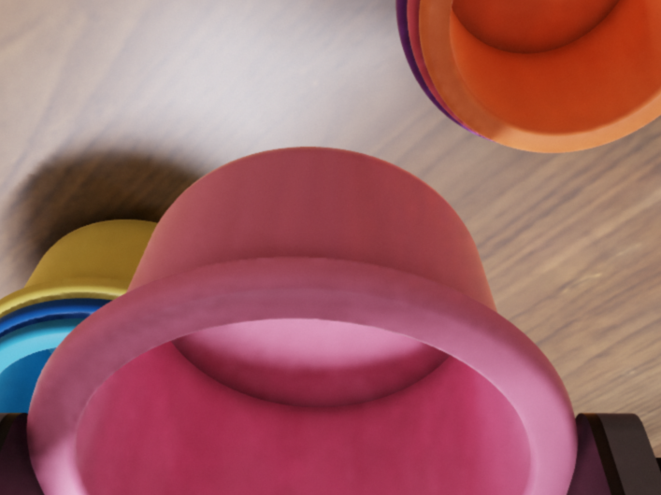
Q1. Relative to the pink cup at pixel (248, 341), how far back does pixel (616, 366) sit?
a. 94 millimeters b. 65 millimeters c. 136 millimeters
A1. c

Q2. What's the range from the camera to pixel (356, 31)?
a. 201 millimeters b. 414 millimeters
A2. a

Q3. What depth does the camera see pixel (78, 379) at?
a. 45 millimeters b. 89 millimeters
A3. b

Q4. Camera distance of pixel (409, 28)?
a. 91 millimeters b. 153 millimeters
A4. b

